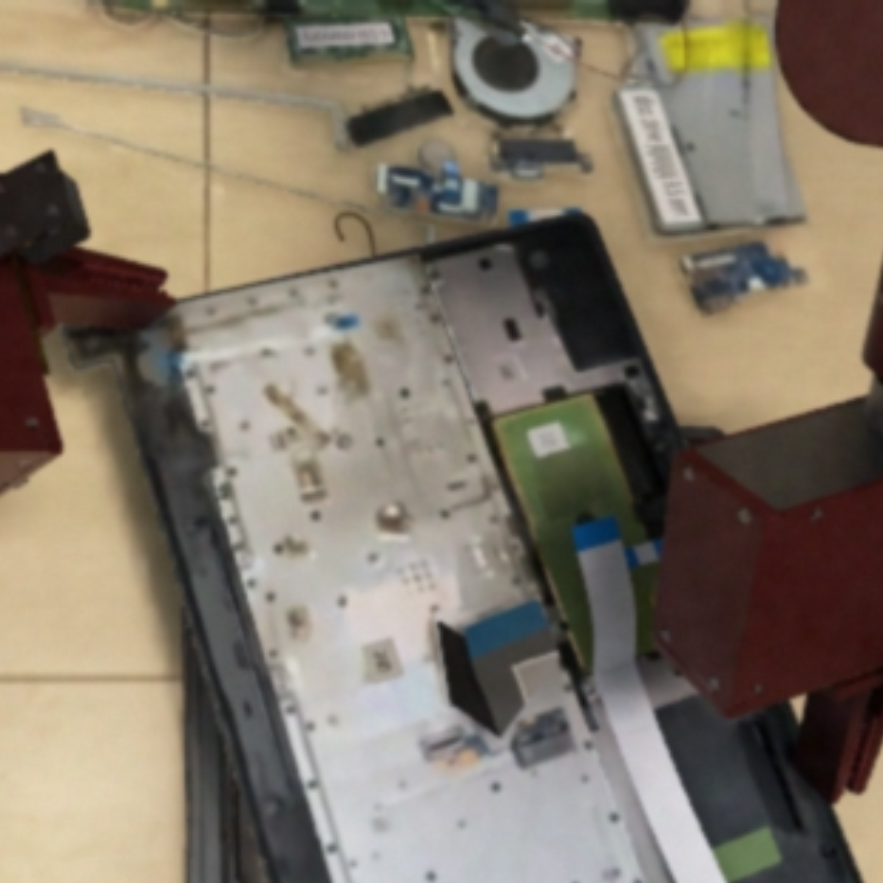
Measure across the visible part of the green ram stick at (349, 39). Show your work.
Physical size ≈ 6.7 cm
Endpoints: (287, 45), (408, 35)
Size in pixels = √((408 - 287)² + (45 - 35)²) = 121 px
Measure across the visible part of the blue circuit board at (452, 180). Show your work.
Physical size ≈ 6.5 cm
Endpoints: (375, 168), (496, 187)
Size in pixels = √((496 - 375)² + (187 - 168)²) = 122 px
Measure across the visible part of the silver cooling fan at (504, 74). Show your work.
Physical size ≈ 7.2 cm
Endpoints: (448, 69), (578, 81)
Size in pixels = √((578 - 448)² + (81 - 69)²) = 131 px
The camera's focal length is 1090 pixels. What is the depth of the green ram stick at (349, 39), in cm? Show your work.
Distance from the camera = focal length · physical size / size in pixels = 1090 · 6.7 / 121 = 60.4 cm
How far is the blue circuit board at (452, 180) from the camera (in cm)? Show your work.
Distance from the camera = focal length · physical size / size in pixels = 1090 · 6.5 / 122 = 58.1 cm
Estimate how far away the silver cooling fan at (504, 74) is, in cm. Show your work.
Distance from the camera = focal length · physical size / size in pixels = 1090 · 7.2 / 131 = 59.9 cm
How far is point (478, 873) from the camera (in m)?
0.423
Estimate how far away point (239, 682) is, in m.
0.431
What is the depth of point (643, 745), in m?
0.445
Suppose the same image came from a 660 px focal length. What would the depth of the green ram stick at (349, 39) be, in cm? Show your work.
Distance from the camera = focal length · physical size / size in pixels = 660 · 6.7 / 121 = 36.5 cm
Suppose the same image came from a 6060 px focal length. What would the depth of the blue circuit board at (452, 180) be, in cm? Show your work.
Distance from the camera = focal length · physical size / size in pixels = 6060 · 6.5 / 122 = 322.9 cm
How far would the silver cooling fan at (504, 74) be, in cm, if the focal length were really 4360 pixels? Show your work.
Distance from the camera = focal length · physical size / size in pixels = 4360 · 7.2 / 131 = 239.6 cm
